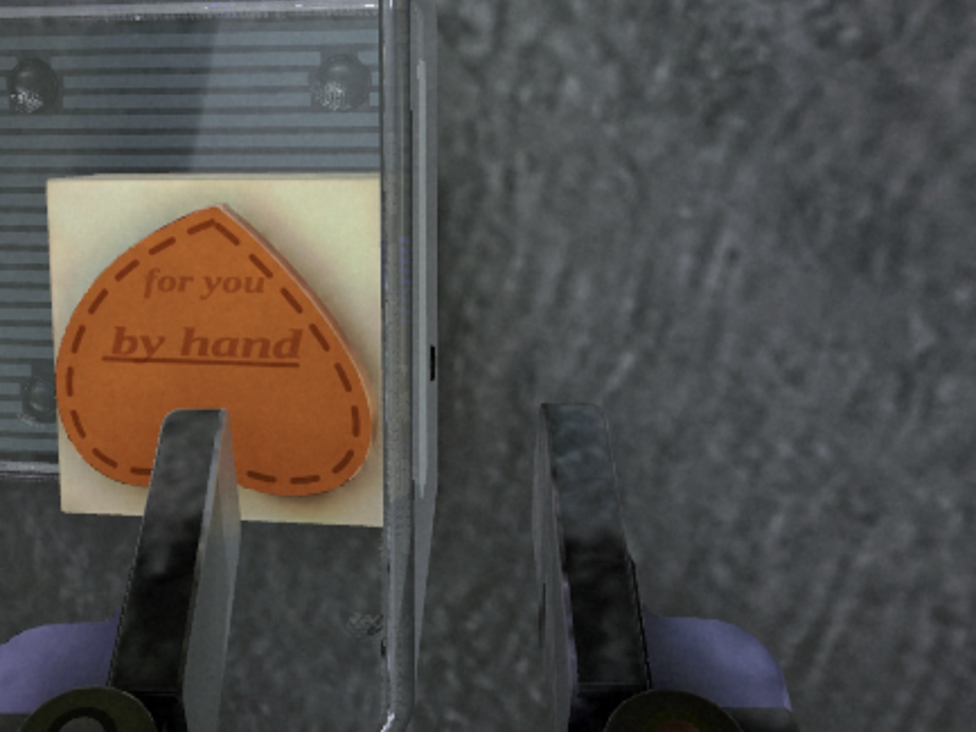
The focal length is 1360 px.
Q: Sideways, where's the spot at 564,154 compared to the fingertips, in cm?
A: 2.7 to the right
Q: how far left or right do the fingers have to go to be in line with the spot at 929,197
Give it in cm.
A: 7.9 to the right
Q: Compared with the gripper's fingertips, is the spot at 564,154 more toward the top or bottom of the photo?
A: top
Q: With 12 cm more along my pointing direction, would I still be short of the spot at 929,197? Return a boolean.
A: false
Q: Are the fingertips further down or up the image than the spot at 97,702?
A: up
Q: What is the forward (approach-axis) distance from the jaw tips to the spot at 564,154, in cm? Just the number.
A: 7.0
